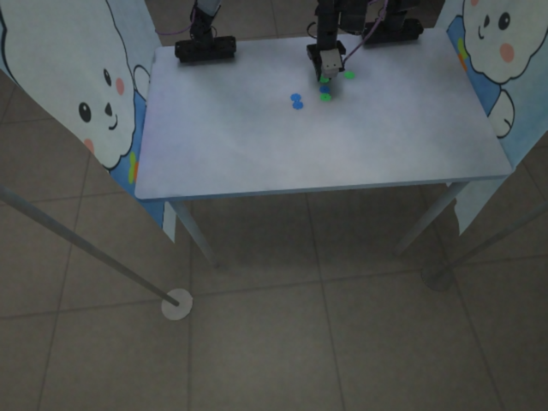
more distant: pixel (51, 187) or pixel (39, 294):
pixel (51, 187)
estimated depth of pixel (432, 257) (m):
1.50
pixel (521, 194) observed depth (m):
1.63
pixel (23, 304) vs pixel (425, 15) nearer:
pixel (23, 304)
